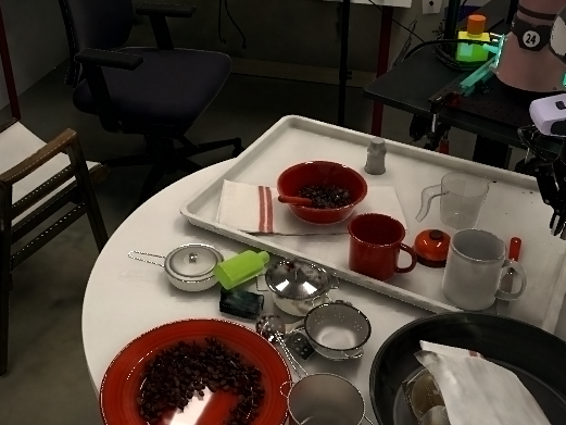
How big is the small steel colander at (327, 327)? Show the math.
Real span ≈ 9.4 cm
Edge pixels: (304, 318), (366, 342)
Span in the image = √((366 − 304)² + (342 − 318)²) = 66 px
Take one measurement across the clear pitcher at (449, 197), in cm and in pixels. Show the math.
Real span ≈ 10.5 cm
Edge pixels: (421, 191), (482, 206)
Span in the image = √((482 − 421)² + (206 − 191)²) = 63 px
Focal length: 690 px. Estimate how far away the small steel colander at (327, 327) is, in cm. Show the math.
Distance = focal length × real span ÷ span in the image = 690 × 9.4 ÷ 66 = 98.3 cm
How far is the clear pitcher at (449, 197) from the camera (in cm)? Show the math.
Distance = focal length × real span ÷ span in the image = 690 × 10.5 ÷ 63 = 115.0 cm
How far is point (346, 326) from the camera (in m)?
1.031
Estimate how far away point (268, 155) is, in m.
1.473
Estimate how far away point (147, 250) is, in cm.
122.0
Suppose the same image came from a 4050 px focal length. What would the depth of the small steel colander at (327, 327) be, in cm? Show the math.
Distance = focal length × real span ÷ span in the image = 4050 × 9.4 ÷ 66 = 576.8 cm
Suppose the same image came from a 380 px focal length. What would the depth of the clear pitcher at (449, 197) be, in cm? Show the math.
Distance = focal length × real span ÷ span in the image = 380 × 10.5 ÷ 63 = 63.3 cm
